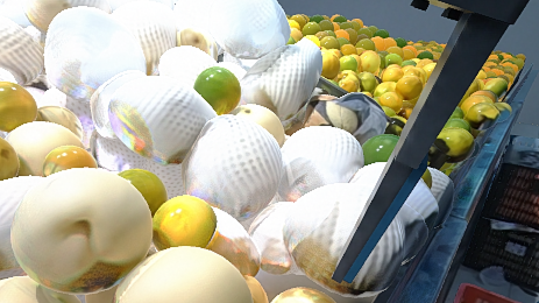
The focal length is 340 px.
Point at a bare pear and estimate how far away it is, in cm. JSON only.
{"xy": [84, 224], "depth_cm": 19.2}
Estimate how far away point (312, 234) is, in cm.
25.6
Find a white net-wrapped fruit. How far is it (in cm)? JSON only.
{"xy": [151, 128], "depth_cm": 29.4}
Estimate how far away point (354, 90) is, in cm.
60.8
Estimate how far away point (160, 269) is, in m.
0.206
